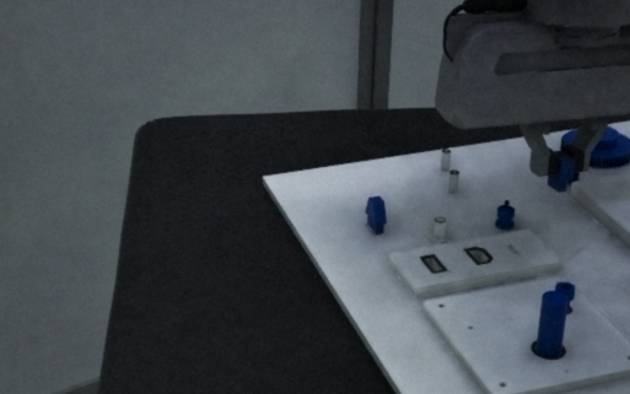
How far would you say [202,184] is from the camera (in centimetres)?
96.8

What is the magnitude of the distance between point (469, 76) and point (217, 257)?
235 millimetres

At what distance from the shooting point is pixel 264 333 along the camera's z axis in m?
0.781

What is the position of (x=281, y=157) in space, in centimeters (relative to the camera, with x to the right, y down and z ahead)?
(-3.0, -3.5, 101.4)

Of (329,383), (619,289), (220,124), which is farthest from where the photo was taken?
(220,124)

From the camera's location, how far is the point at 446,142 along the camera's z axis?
104.3 cm

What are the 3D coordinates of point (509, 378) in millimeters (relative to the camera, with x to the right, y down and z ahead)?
(121, 113, 717)

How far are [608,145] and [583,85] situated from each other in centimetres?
17.7

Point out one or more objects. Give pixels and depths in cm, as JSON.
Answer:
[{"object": "blue block", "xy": [372, 205], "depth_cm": 87.7}, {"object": "blue peg", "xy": [550, 329], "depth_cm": 72.7}]

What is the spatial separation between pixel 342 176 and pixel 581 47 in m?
0.244

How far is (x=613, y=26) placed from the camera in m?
0.788

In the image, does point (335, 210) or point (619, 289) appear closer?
point (619, 289)

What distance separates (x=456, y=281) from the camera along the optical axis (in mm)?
814

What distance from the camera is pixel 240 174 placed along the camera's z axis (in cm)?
98.5

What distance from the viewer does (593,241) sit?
88.0cm

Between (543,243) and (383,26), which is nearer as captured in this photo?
(543,243)

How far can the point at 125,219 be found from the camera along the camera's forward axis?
908 millimetres

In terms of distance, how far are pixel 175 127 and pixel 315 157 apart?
145 mm
